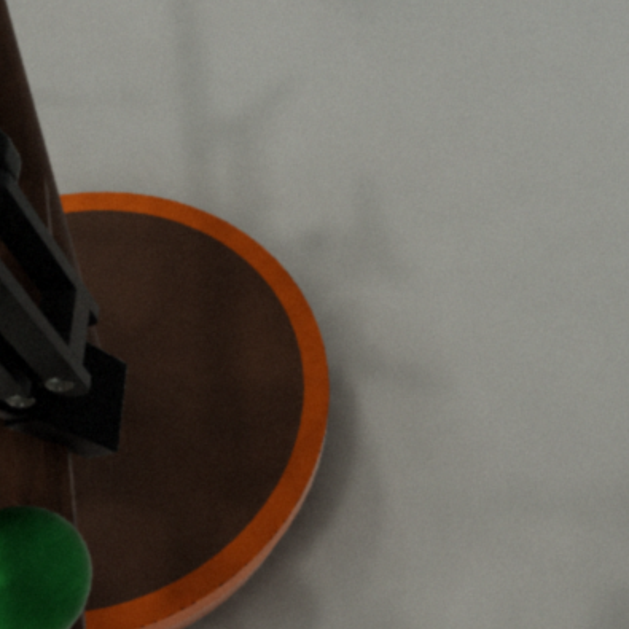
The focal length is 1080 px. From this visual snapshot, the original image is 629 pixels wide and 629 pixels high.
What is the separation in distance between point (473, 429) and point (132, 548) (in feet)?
0.370

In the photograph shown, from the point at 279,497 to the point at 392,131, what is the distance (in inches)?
6.41

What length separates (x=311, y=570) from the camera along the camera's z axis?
0.316 m

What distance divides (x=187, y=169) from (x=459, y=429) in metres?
0.134

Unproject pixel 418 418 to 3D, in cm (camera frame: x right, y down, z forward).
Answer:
(3.3, 3.2, 34.0)

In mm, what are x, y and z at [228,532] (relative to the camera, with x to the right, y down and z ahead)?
(-21, 55, 283)

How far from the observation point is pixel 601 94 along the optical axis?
409 millimetres

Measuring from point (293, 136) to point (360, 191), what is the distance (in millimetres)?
34

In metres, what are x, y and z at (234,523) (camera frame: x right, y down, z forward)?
(-0.020, 0.053, 0.284)

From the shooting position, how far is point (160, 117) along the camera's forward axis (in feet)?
1.297

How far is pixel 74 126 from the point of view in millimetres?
392

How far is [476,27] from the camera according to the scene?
1.393ft

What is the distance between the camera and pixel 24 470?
19.8 cm

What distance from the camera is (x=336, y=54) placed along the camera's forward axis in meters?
0.414

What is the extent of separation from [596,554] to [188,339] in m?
0.135

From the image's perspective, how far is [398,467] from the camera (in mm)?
331

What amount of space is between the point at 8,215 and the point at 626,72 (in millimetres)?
319

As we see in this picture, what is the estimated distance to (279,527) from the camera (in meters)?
0.284
